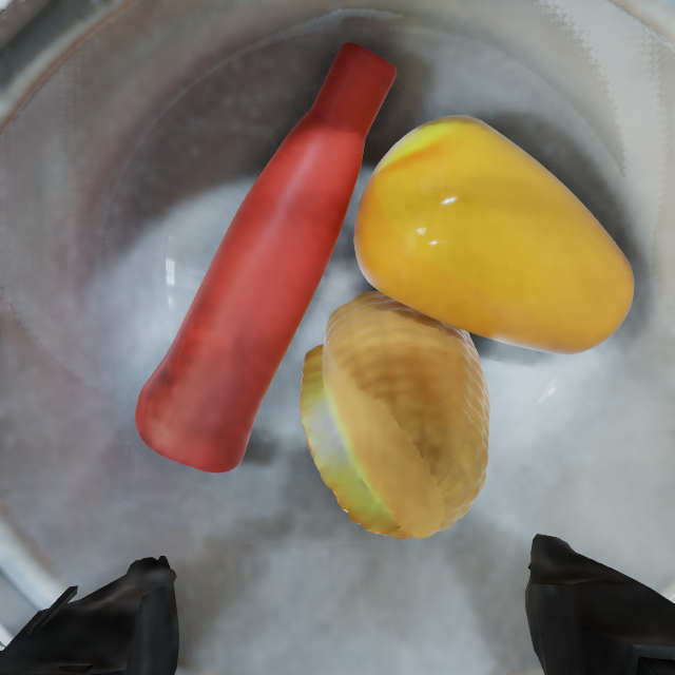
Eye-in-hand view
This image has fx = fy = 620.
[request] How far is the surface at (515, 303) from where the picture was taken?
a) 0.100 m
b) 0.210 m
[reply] a
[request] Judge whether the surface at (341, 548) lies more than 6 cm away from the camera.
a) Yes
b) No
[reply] a
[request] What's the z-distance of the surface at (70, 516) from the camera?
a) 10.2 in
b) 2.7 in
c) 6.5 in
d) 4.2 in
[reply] d
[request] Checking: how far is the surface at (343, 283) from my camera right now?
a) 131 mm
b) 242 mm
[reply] a
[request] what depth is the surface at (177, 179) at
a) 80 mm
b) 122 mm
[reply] b
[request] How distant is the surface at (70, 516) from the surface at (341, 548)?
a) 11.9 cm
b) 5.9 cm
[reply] b
